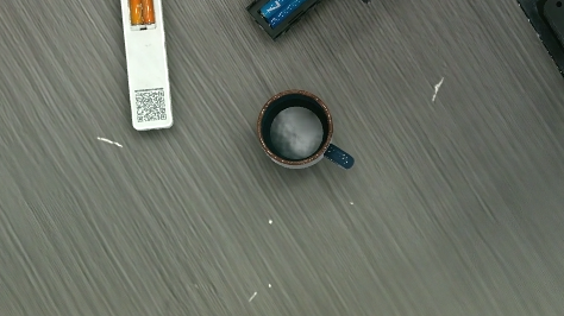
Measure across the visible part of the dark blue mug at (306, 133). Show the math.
Physical span ~ 6.1 cm
Opposite edges: (267, 155), (331, 121)
Apparent span = sqrt((331 - 267)**2 + (155 - 121)**2) = 72 px
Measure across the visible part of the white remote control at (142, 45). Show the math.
Physical span ~ 3.6 cm
Opposite edges: (125, 47), (165, 43)
Apparent span = sqrt((165 - 125)**2 + (47 - 43)**2) = 40 px
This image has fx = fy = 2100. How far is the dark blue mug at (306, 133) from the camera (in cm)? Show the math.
Distance = focal length * physical span / apparent span = 2100 * 6.1 / 72 = 177.9 cm
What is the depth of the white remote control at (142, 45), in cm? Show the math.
Distance = focal length * physical span / apparent span = 2100 * 3.6 / 40 = 189.0 cm
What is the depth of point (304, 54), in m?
1.865
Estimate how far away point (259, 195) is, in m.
1.858
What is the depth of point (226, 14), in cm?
187.2
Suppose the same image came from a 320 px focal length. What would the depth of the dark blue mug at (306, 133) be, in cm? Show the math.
Distance = focal length * physical span / apparent span = 320 * 6.1 / 72 = 27.1 cm
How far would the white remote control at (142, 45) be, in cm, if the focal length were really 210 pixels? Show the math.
Distance = focal length * physical span / apparent span = 210 * 3.6 / 40 = 18.9 cm
